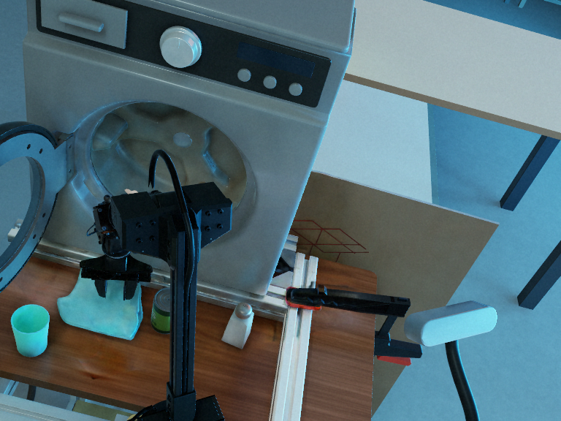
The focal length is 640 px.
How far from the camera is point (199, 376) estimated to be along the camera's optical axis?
933mm

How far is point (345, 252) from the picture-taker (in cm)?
119.2

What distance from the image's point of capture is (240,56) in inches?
29.52

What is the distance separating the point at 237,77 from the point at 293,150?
11.7 centimetres

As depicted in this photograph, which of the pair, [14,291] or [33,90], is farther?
[14,291]

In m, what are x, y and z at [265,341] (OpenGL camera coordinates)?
(-0.024, -0.207, -1.002)

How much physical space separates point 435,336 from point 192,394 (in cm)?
26.4

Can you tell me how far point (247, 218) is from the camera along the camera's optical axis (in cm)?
91.6

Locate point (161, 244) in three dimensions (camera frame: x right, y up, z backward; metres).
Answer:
(-0.109, -0.031, -0.579)

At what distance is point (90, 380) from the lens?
88.9 cm

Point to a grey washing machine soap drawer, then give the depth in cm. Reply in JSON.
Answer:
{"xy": [93, 27], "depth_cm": 73.3}

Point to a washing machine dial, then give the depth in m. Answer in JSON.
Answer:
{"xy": [178, 51], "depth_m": 0.736}

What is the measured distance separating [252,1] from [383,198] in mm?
459

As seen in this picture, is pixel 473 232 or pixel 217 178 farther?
pixel 473 232

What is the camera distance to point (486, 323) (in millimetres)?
585

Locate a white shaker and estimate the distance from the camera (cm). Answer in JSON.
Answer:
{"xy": [240, 320], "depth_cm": 94.8}

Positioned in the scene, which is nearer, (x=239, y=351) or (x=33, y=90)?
(x=33, y=90)

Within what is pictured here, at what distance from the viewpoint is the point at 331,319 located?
106.5 cm

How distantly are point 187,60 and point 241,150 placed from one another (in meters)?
0.141

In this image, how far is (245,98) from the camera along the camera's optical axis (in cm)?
78.1

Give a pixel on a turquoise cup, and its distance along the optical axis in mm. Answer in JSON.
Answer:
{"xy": [35, 321], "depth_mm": 900}
